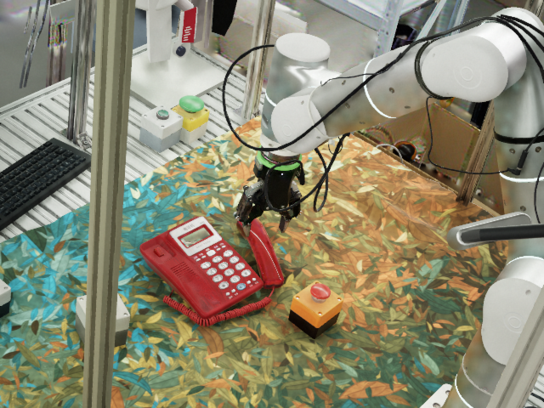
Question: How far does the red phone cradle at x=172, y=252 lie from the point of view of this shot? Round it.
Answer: About 7 feet

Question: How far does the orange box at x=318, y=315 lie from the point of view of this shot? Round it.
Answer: About 7 feet

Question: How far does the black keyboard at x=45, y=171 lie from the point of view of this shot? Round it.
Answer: About 8 feet

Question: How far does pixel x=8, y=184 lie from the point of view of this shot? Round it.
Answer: About 8 feet

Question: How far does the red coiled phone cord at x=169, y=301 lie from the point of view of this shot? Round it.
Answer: About 7 feet

